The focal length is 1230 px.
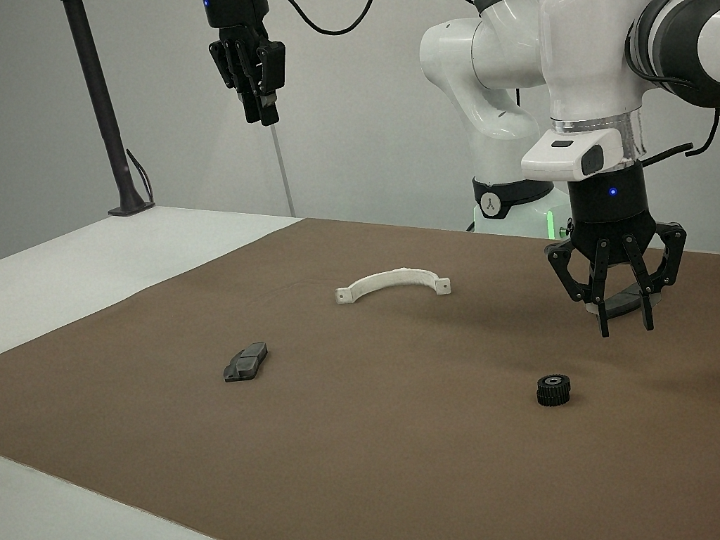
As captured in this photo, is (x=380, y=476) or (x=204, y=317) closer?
(x=380, y=476)

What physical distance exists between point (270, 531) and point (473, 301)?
55.8 centimetres

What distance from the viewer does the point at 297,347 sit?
4.974 ft

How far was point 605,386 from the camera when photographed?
1256mm

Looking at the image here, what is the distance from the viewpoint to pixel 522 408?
1.24 m

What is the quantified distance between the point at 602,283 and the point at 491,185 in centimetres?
70.5

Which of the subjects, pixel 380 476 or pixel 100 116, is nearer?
pixel 380 476

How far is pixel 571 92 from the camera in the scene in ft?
3.73

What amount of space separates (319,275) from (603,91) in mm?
730

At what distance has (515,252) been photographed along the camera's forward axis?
5.651ft

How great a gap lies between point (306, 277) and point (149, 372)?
1.109 ft

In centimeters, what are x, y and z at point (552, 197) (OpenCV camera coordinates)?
(30.3, -11.4, 193.4)

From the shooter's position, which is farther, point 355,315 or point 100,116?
point 100,116

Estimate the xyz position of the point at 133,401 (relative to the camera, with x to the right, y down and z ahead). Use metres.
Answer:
(-0.266, 0.155, 1.437)

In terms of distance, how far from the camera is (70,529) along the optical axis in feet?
3.81

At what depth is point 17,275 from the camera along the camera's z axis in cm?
208.2

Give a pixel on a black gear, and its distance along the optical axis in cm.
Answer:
[551, 388], 122.6 cm

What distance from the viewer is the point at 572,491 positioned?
1065 mm
